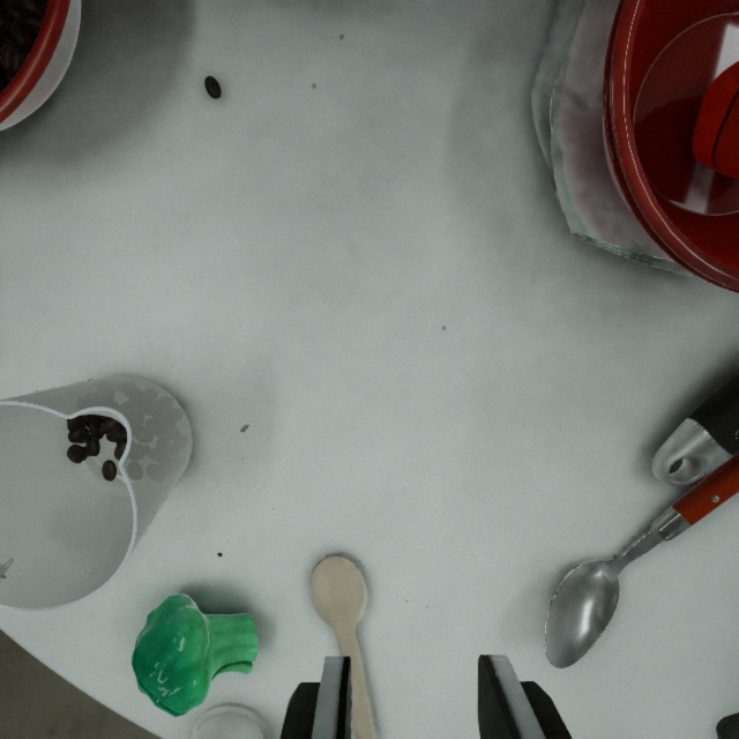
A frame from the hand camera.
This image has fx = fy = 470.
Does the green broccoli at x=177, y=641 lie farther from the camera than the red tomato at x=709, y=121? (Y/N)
Y.
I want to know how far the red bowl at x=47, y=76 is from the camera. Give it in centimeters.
Around 18.5 centimeters.
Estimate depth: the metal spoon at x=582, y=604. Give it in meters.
0.273 meters or so.
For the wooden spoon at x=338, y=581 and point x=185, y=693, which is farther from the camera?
It would be the wooden spoon at x=338, y=581.
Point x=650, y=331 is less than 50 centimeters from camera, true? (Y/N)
Y.
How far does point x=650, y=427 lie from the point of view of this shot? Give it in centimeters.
The depth is 25.8 centimeters.
